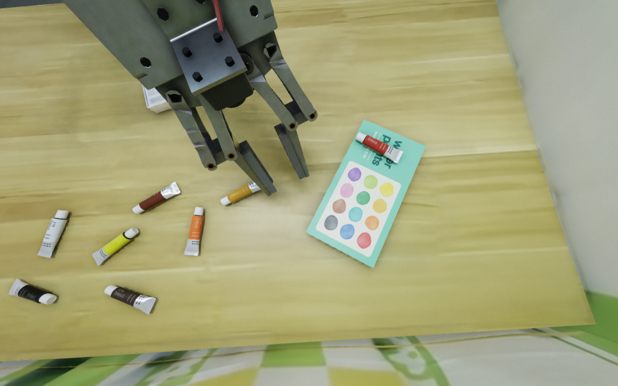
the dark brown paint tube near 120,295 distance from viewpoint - 24.5 cm.
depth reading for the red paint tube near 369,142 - 25.7 cm.
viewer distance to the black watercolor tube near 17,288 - 25.4 cm.
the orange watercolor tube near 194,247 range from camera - 26.0 cm.
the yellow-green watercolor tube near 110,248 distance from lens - 26.0 cm.
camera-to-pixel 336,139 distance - 29.7 cm.
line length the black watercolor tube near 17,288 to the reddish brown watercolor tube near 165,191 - 21.8 cm.
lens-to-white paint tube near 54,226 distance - 26.8 cm.
